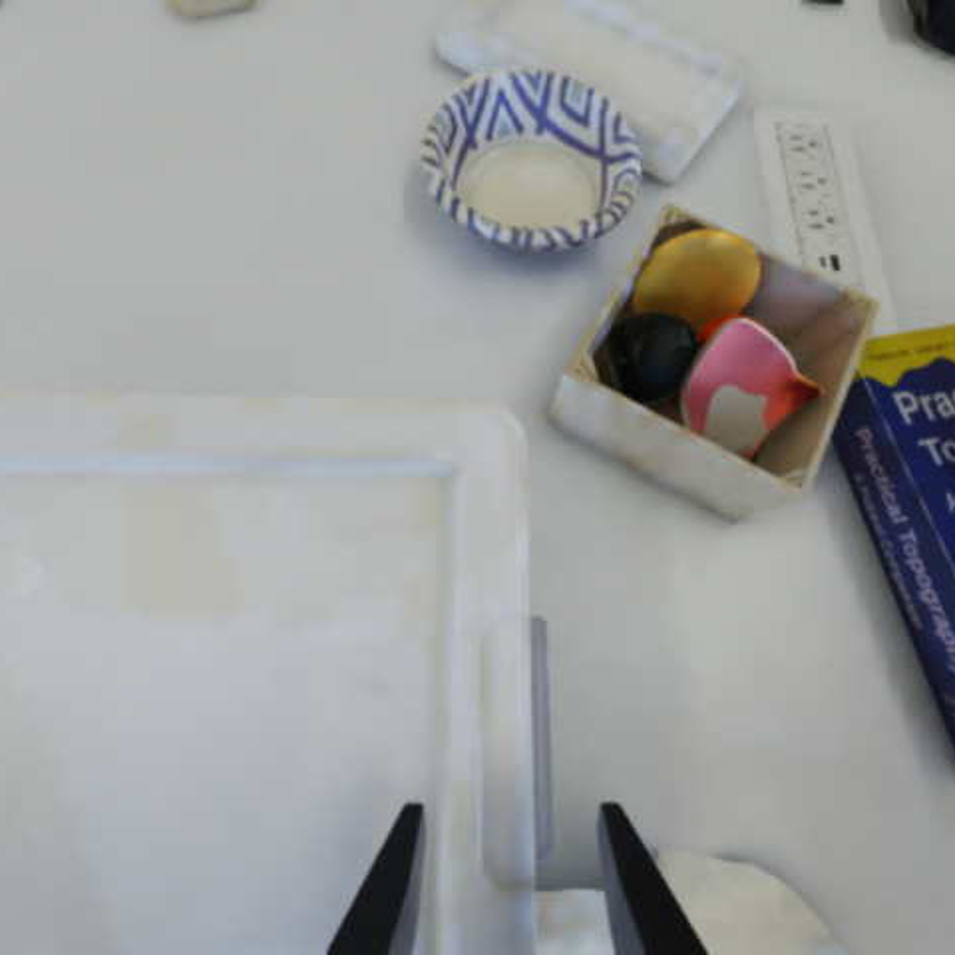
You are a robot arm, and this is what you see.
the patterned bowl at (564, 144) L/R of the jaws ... right
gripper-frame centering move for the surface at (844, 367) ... right 18.0 centimeters / up 6.7 centimeters
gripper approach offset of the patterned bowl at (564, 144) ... 35.1 centimeters
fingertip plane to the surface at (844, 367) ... 18.0 centimeters
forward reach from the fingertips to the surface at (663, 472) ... 18.0 centimeters
